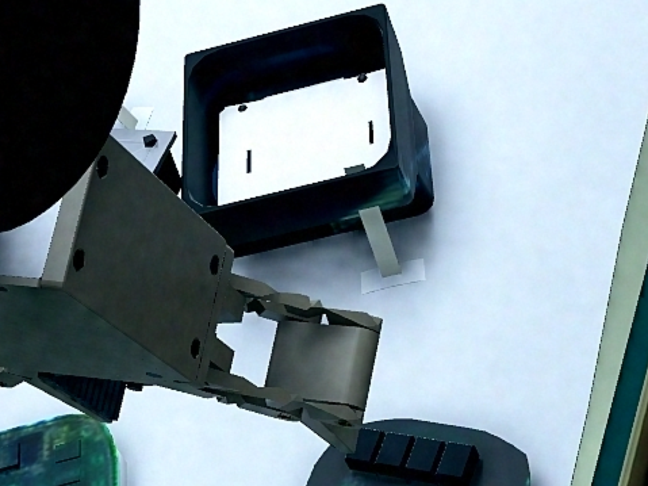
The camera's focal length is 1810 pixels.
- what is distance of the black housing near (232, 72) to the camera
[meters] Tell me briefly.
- The black housing near (232, 72) lies at roughly 0.758 m from the camera.
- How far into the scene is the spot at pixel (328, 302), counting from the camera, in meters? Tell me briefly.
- Seen from the camera, the spot at pixel (328, 302) lies at a depth of 0.714 m.
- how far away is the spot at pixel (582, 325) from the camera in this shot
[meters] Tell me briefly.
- Measured from the camera, the spot at pixel (582, 325) is 0.669 m away.
